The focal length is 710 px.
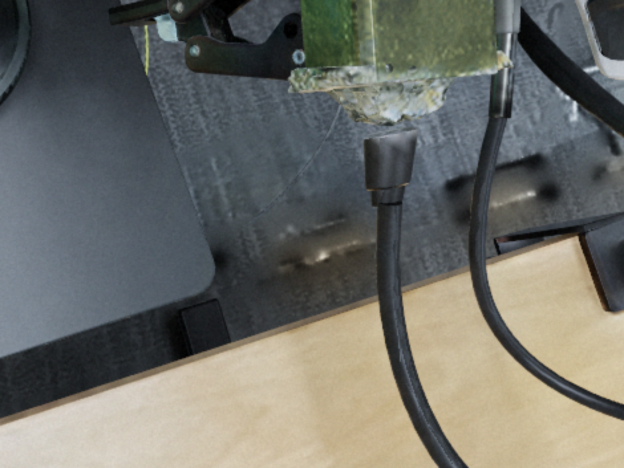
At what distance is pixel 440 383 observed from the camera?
409mm

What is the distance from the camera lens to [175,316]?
108.8cm

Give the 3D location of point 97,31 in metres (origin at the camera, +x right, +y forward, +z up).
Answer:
(-0.110, 0.348, 0.105)

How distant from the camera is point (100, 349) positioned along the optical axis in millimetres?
1039

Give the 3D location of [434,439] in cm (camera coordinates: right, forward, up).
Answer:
(2.7, 17.5, -4.7)

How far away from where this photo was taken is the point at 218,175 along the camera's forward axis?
113.8 cm

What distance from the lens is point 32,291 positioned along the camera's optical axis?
1.059 ft

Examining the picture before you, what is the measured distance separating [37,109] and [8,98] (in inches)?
0.60

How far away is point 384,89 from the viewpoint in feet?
0.50

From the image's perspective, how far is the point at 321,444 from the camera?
0.38m

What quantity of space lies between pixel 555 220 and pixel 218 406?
1113 mm

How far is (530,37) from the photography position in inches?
9.44

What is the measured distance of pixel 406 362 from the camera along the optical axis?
0.17m

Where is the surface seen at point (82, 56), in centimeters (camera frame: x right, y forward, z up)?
(-11.6, 34.4, 9.1)

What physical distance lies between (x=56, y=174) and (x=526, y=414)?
286 millimetres
